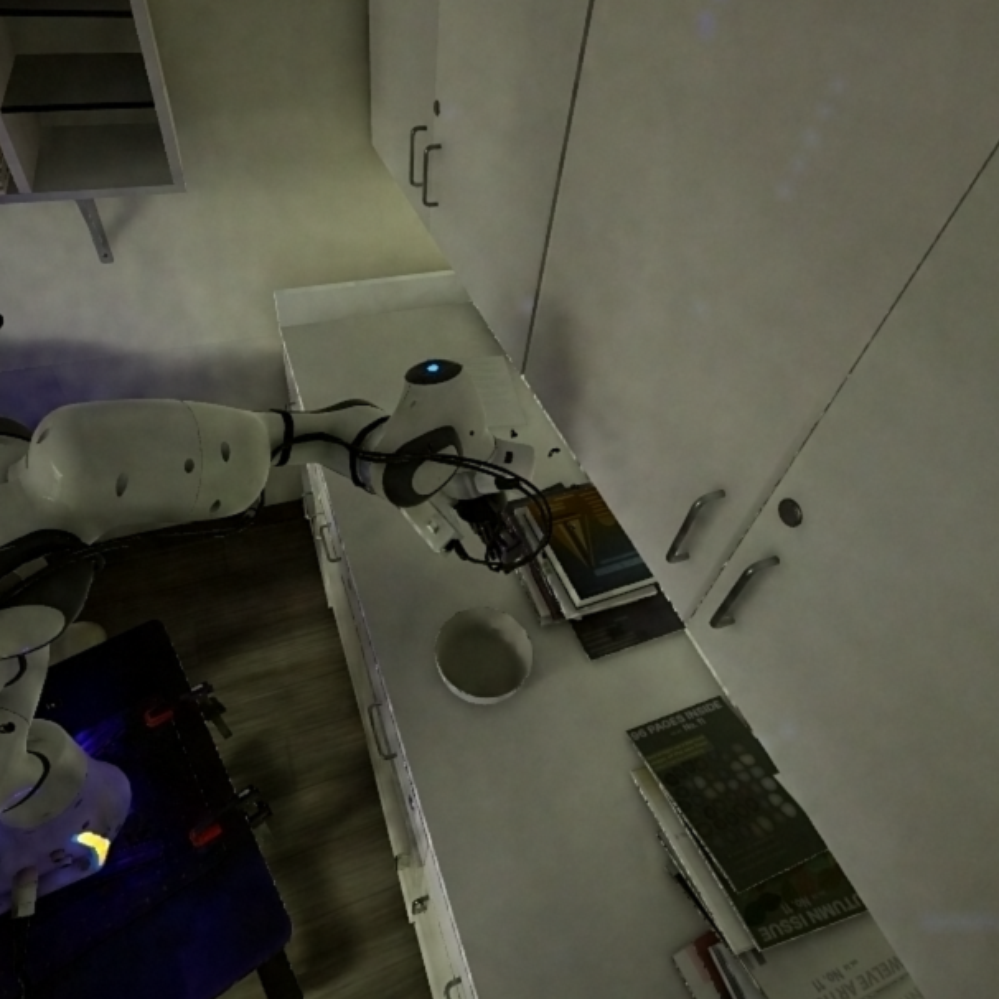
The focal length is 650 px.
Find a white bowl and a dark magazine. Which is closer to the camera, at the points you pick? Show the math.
White bowl: at (482, 650), depth: about 119.4 cm
Dark magazine: at (813, 889), depth: about 90.2 cm
Compare the depths: 90.2 < 119.4
Closer to the camera: dark magazine
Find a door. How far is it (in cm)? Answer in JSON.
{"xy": [398, 28], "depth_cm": 120.4}
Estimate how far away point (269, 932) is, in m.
0.925
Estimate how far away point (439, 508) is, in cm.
83.6
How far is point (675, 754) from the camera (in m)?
1.079
